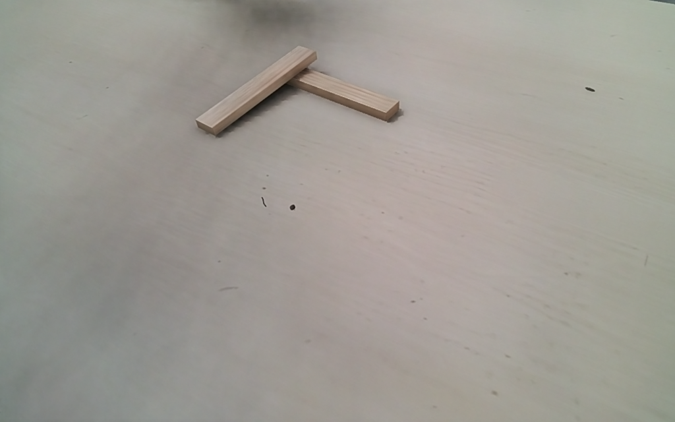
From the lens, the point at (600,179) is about 303 millimeters away.
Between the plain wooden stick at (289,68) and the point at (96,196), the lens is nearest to the point at (96,196).
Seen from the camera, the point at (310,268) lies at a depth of 260 millimeters.
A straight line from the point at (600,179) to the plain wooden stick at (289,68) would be 223 millimeters long.
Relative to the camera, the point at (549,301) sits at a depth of 240 millimeters.
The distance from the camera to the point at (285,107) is 373 millimeters.
